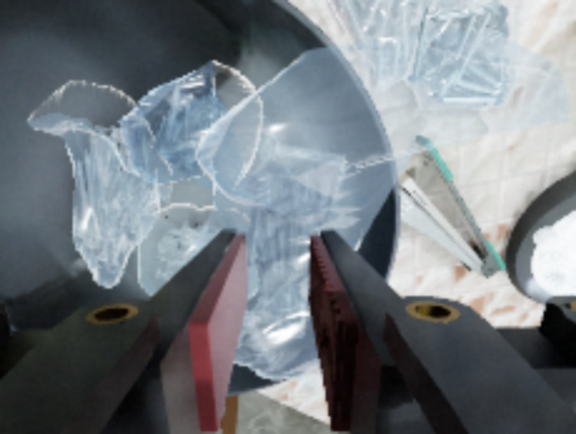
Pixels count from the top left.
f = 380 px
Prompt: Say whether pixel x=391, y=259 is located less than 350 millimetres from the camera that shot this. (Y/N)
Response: Y

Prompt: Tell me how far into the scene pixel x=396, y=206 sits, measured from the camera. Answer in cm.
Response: It's roughly 17.2 centimetres from the lens.

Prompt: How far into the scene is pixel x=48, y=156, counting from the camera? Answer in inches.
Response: Pixel x=48, y=156 sits about 7.8 inches away.

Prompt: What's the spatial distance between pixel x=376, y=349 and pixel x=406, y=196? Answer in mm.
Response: Roughly 183 millimetres.

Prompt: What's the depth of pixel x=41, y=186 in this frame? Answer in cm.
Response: Around 20.0 centimetres.

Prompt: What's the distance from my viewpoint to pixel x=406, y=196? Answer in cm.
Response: Approximately 21.8 centimetres.

